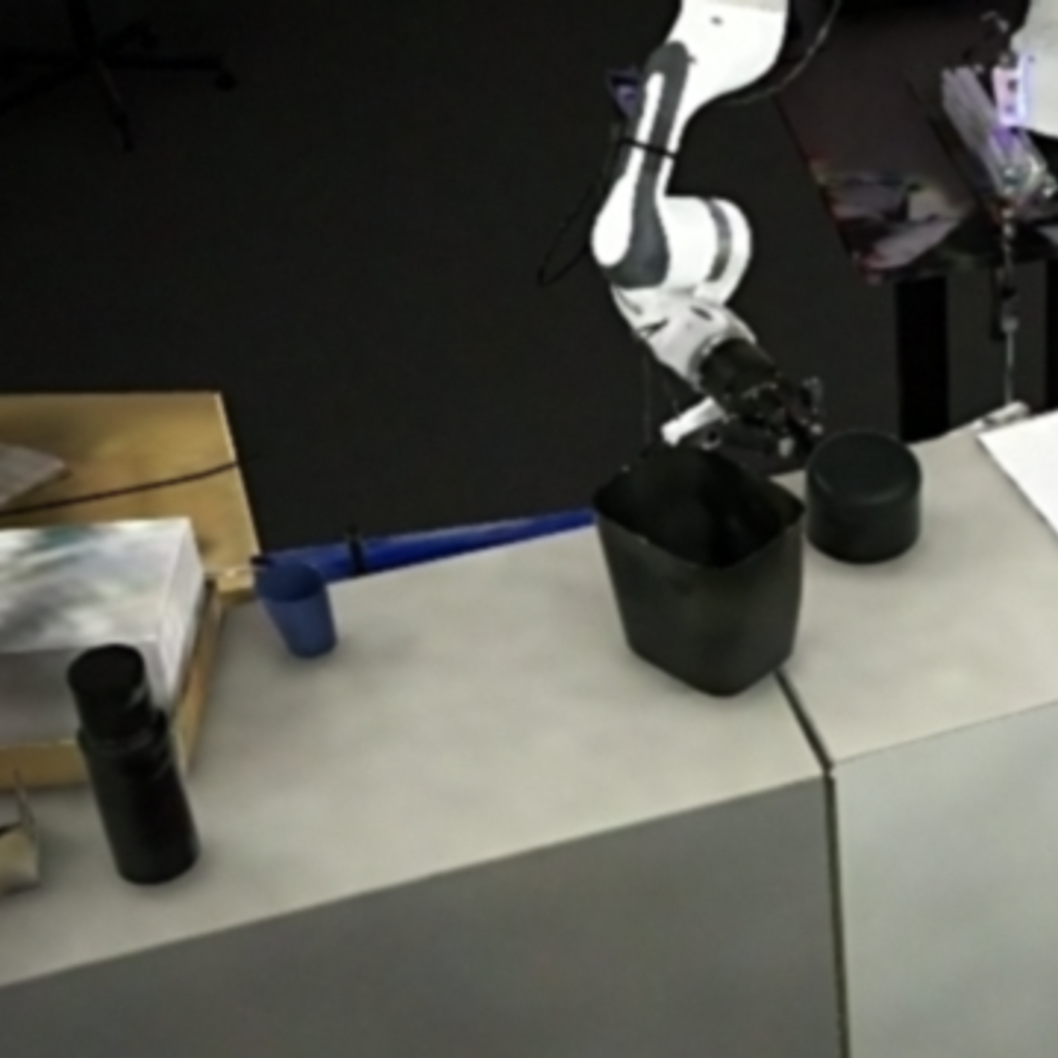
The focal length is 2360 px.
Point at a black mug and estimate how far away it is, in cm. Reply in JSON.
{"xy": [856, 486], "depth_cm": 236.3}
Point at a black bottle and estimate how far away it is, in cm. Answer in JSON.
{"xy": [142, 739], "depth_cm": 198.3}
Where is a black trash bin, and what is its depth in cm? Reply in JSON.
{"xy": [718, 612], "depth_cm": 216.4}
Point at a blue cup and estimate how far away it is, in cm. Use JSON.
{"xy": [307, 630], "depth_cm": 228.7}
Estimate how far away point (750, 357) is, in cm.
251.6
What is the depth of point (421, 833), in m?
2.107
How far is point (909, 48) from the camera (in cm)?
317.4
